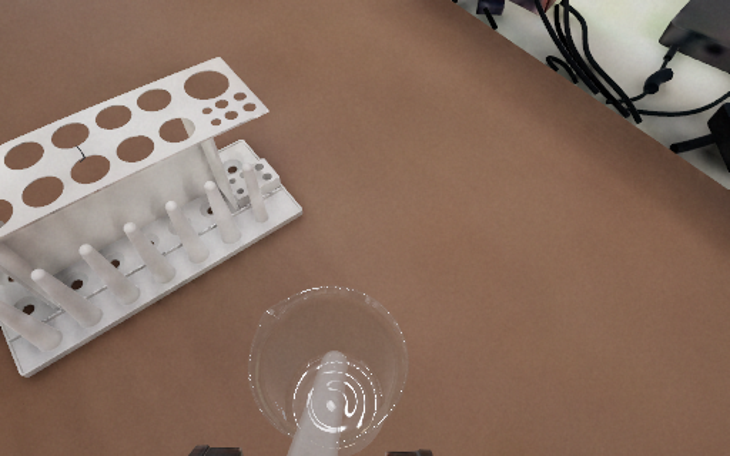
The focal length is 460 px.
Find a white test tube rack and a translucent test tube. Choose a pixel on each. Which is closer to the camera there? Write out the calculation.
White test tube rack: at (62, 324), depth ≈ 32.8 cm
Translucent test tube: at (320, 432), depth ≈ 16.7 cm
Compare the depths: 16.7 < 32.8
Closer: translucent test tube
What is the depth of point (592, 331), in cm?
33.9
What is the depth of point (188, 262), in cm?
35.6
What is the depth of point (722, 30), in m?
0.494
